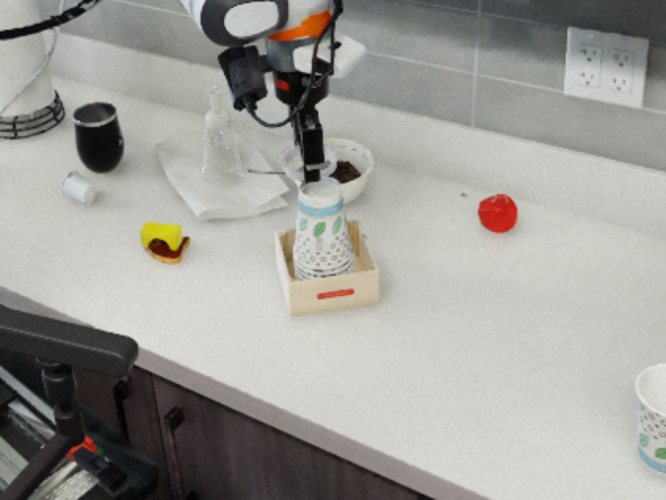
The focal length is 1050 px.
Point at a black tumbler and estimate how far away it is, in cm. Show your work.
Pixel: (107, 155)
Endpoints: (95, 101), (102, 173)
Size in pixels = sqrt((102 - 95)**2 + (173 - 101)**2) = 72 px
Physical size ~ 13.3 cm
Depth = focal length * physical size / size in pixels = 1050 * 13.3 / 72 = 194.0 cm
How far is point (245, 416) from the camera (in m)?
1.459
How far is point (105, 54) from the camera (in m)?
2.151
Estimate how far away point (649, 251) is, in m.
1.570
